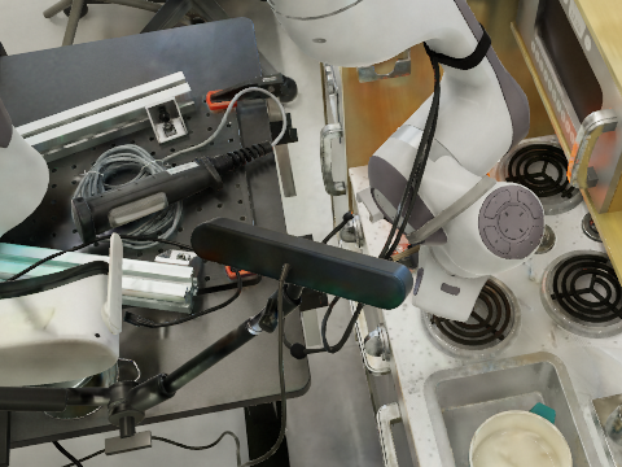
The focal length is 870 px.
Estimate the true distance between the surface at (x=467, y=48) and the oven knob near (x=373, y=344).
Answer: Somewhere around 52.7 centimetres.
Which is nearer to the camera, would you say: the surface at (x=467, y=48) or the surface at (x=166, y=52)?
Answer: The surface at (x=467, y=48), I think.
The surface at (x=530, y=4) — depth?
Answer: 104.3 centimetres from the camera.
